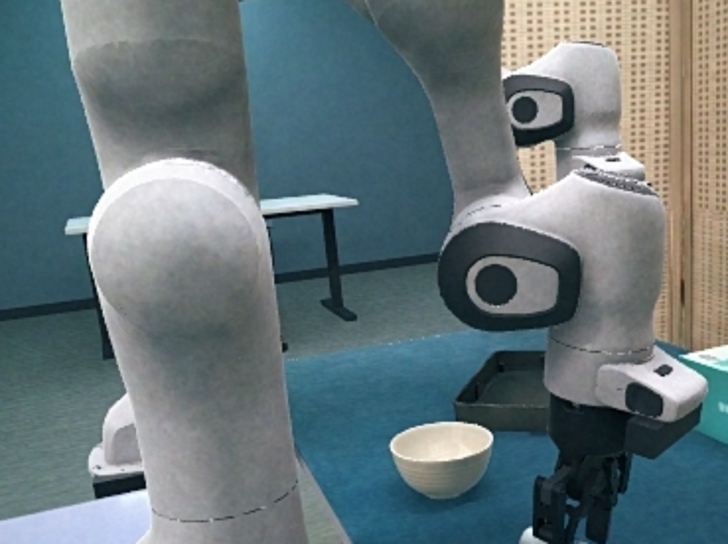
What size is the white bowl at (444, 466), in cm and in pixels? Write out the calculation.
Real size ≈ 10.5 cm
Edges: (395, 460), (489, 460)
Size in pixels = 489 - 395 = 94 px
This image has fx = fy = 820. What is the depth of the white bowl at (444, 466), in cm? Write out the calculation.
Distance from the camera = focal length · real size / size in pixels = 820 · 10.5 / 94 = 91.6 cm
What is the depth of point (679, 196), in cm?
184.8
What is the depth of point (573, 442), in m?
0.676
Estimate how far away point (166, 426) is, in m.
0.558
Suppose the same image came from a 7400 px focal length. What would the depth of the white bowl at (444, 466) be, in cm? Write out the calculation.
Distance from the camera = focal length · real size / size in pixels = 7400 · 10.5 / 94 = 826.6 cm
